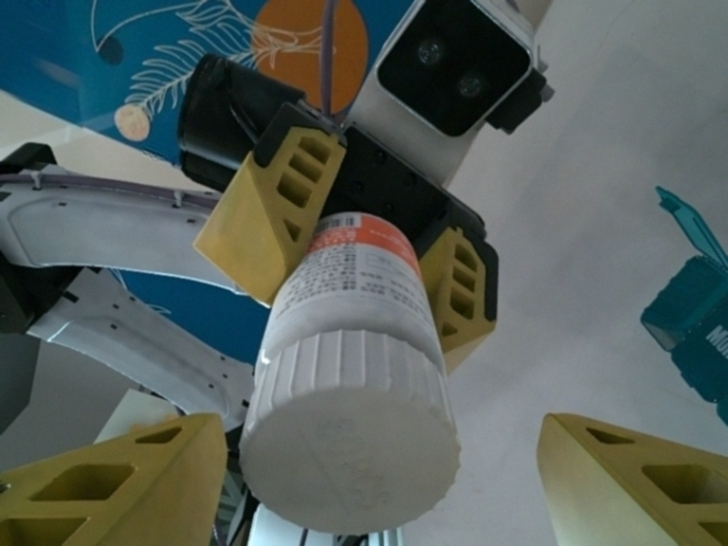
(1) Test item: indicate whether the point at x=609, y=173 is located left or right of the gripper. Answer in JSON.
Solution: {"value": "right"}
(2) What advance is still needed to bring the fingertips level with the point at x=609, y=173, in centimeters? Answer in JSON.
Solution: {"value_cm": 25}
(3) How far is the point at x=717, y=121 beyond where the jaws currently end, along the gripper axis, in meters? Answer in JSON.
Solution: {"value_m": 0.19}
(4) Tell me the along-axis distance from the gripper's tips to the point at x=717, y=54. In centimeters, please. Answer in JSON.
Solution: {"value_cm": 23}
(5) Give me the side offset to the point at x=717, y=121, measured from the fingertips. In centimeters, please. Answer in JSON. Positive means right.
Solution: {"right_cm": 19}
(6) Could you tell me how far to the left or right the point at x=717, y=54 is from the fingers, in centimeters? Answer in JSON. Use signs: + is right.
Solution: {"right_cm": 20}
